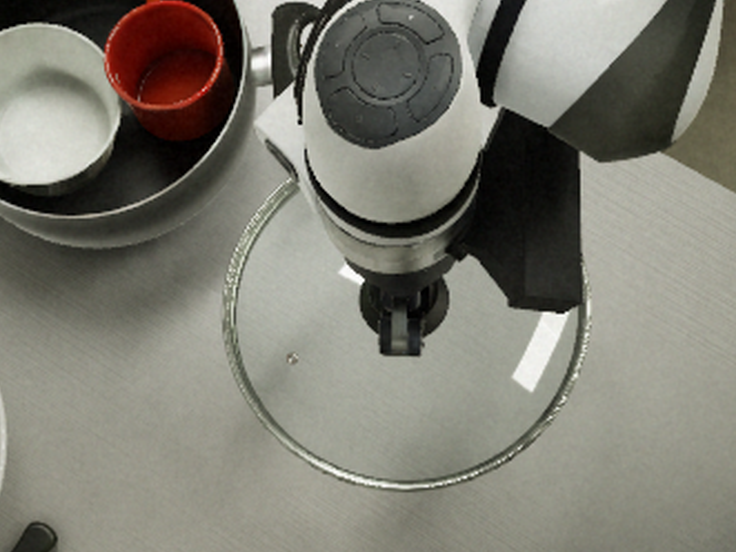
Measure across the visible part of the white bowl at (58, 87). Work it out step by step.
Real size ≈ 12.6 cm
Edges: (2, 182), (71, 31)
Apparent size = √((71 - 2)² + (182 - 31)²) = 166 px
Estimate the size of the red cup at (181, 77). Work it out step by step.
Real size ≈ 11.0 cm
Edges: (129, 12), (218, 124)
Apparent size = √((218 - 129)² + (124 - 12)²) = 143 px
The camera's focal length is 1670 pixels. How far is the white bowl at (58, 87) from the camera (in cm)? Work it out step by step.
Distance = focal length · real size / apparent size = 1670 · 12.6 / 166 = 126.8 cm
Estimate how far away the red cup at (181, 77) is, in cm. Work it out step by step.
Distance = focal length · real size / apparent size = 1670 · 11.0 / 143 = 128.5 cm
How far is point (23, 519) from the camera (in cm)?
124.3
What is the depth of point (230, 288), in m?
1.140
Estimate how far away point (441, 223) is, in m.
0.853
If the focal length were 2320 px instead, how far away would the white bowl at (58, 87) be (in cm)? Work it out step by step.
Distance = focal length · real size / apparent size = 2320 · 12.6 / 166 = 176.1 cm
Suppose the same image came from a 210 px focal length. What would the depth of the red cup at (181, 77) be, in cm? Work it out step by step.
Distance = focal length · real size / apparent size = 210 · 11.0 / 143 = 16.2 cm
